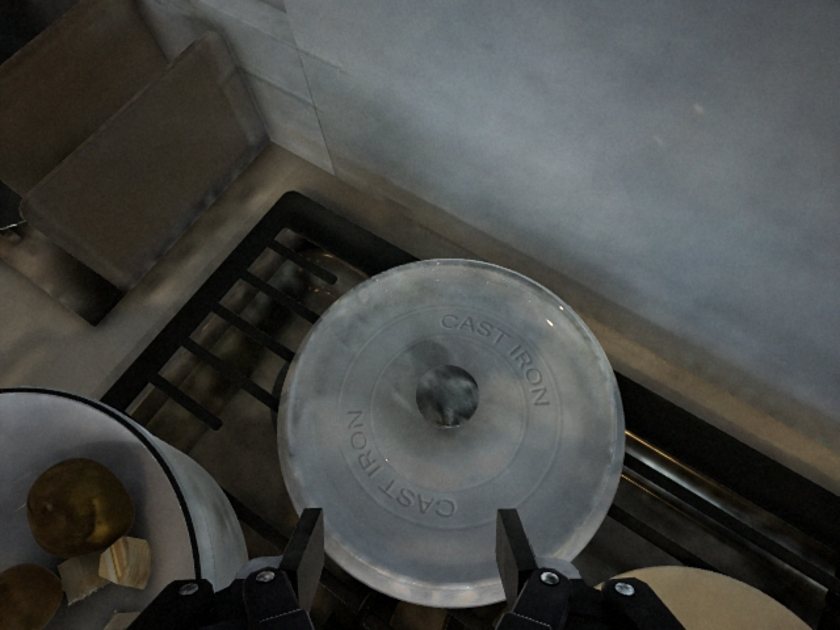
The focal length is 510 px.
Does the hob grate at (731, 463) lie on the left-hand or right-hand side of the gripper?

Confirmed: right.

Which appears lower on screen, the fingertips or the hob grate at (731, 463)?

In the image, the fingertips appear lower than the hob grate at (731, 463).

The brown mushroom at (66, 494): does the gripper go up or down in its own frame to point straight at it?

To aim directly at the brown mushroom at (66, 494), the end effector must shift, in its own frame, down.

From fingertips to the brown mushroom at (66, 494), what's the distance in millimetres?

Roughly 239 mm.

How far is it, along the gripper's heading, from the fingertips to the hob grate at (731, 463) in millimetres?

Approximately 148 mm.

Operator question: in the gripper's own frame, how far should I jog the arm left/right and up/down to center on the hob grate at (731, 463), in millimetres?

Move the gripper 214 mm right and 40 mm down.

